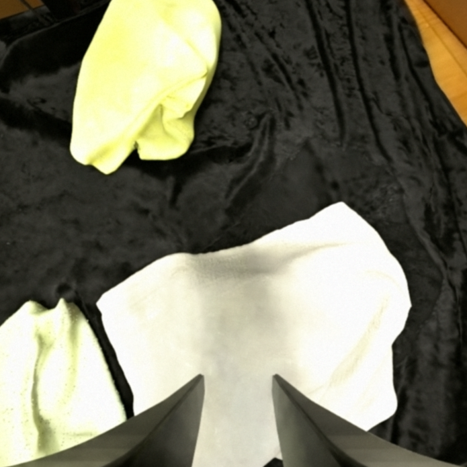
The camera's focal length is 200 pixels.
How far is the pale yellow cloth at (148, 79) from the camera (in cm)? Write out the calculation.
Physical size ≈ 11.9 cm
Endpoints: (83, 59), (204, 97)
Size in pixels = √((204 - 83)² + (97 - 59)²) = 127 px
Depth = focal length × physical size / size in pixels = 200 × 11.9 / 127 = 18.7 cm
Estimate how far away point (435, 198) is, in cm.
21.2
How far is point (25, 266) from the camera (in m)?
0.197
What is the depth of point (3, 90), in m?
0.223
